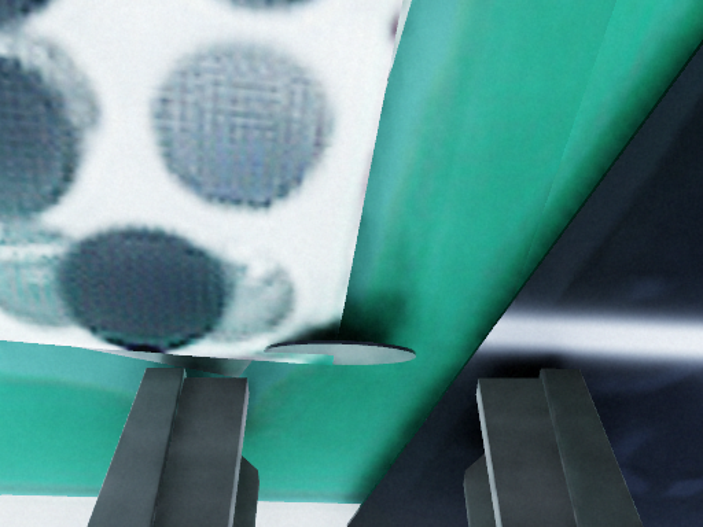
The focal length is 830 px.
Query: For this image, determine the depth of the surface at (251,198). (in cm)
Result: Approximately 8.1 cm
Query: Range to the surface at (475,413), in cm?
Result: Approximately 10.8 cm
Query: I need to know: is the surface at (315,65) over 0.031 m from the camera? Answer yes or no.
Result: Yes
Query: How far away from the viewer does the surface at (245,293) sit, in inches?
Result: Approximately 3.5 in
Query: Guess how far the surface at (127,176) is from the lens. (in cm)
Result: Approximately 7.9 cm
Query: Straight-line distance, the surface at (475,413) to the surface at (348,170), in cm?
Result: Approximately 4.3 cm
